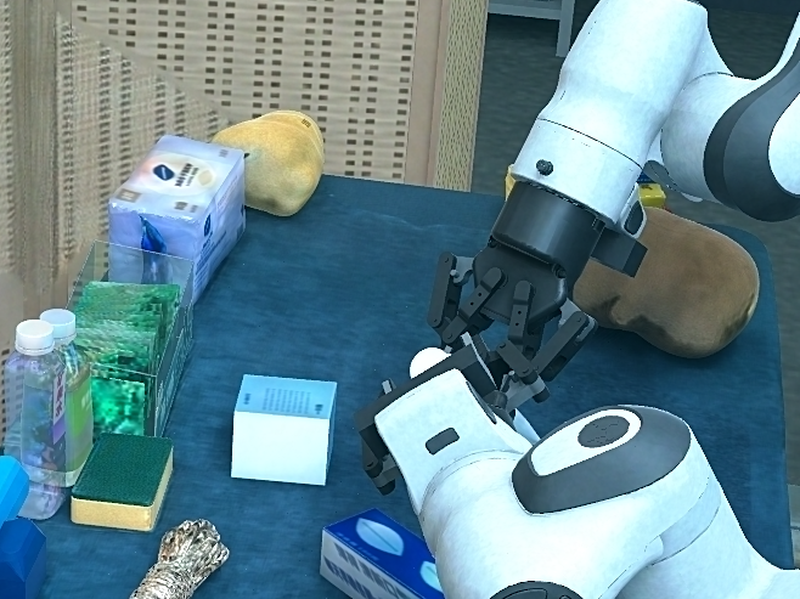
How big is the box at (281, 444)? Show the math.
Real span ≈ 9.5 cm
Edge pixels: (278, 481), (287, 378)
Span in the image = √((287 - 278)² + (481 - 378)²) = 103 px
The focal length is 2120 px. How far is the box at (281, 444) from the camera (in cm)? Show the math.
Depth = focal length · real span / span in the image = 2120 · 9.5 / 103 = 195.5 cm
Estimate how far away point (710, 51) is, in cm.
161.0
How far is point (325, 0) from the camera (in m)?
2.599
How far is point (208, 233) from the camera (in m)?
2.176
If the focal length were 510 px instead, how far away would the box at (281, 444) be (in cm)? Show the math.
Depth = focal length · real span / span in the image = 510 · 9.5 / 103 = 47.0 cm
